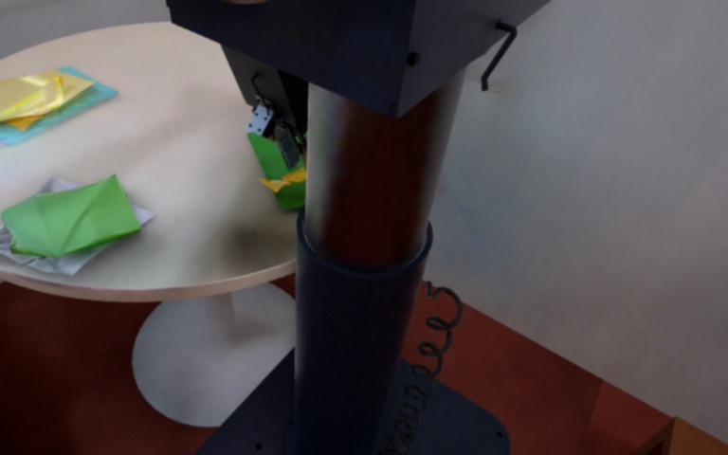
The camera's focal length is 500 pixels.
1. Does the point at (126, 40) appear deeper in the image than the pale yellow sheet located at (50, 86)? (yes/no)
Yes.
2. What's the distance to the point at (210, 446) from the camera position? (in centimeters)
Maybe 92.6 cm.
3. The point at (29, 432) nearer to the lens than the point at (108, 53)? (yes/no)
No.
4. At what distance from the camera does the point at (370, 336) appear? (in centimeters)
Close to 58.4 cm.
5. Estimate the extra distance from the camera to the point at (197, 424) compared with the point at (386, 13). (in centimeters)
Close to 97.2 cm.
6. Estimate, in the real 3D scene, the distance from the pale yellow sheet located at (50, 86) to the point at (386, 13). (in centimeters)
They're about 86.4 cm apart.
